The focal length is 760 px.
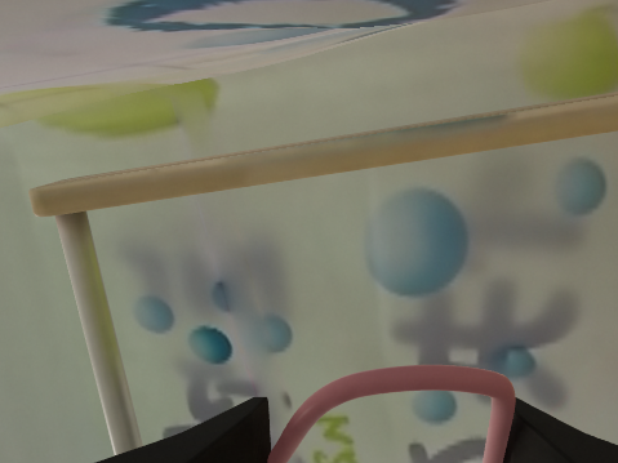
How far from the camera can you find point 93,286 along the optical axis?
0.351 metres

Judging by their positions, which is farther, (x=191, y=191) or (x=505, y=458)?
(x=191, y=191)

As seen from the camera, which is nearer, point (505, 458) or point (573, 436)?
point (573, 436)

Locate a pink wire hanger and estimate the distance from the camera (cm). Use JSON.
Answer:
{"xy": [447, 381], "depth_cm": 11.0}

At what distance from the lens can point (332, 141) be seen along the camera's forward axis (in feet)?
0.997

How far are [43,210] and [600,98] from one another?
235 mm

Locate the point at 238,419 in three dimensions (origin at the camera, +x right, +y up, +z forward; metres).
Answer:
(-0.011, -0.030, 0.125)

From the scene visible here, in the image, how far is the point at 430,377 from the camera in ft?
0.361

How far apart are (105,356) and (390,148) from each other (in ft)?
0.533

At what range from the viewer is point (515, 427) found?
127mm

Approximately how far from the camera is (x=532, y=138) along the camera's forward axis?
284 mm

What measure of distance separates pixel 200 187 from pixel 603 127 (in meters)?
0.162

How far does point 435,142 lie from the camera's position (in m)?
0.293

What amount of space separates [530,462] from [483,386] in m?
0.017

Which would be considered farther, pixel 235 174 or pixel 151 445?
pixel 235 174

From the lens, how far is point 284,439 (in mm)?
135

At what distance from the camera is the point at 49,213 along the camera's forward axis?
33.8 centimetres

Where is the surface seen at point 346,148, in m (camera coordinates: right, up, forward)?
(0.015, 0.033, 0.302)
